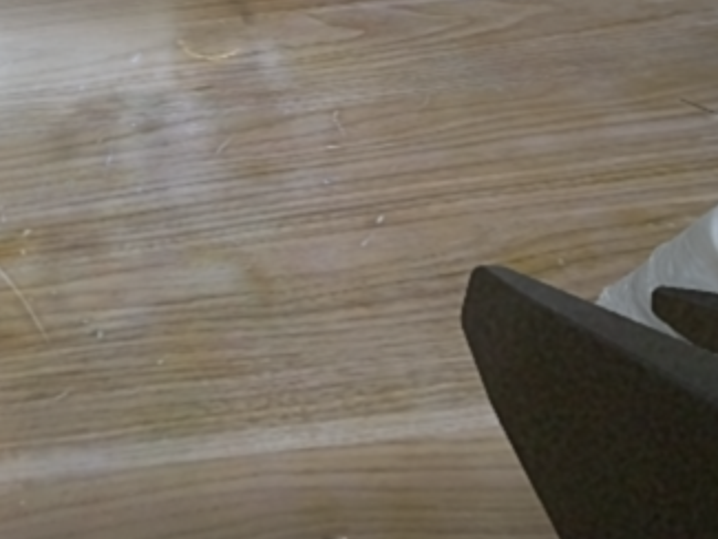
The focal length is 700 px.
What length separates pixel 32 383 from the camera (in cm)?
32.0

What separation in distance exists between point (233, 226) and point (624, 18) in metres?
0.314

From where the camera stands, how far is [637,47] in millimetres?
530

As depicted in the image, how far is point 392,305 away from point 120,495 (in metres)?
0.168

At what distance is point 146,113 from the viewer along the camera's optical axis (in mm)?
410

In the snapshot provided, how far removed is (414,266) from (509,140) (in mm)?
111

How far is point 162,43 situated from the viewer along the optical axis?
1.441 ft

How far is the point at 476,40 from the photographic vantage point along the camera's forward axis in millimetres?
502

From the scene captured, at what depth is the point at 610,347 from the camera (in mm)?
93

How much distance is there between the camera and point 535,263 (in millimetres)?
430

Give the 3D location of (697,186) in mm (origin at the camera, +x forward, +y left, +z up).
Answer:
(482, -171, 51)

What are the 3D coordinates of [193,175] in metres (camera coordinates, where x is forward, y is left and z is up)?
(0.399, 0.098, 0.054)

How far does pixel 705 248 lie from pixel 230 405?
19.4cm

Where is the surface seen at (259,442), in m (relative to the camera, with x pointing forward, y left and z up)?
(0.342, 0.052, -0.080)

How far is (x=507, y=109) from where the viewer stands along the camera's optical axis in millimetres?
479

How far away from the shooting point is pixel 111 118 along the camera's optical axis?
40.2 centimetres
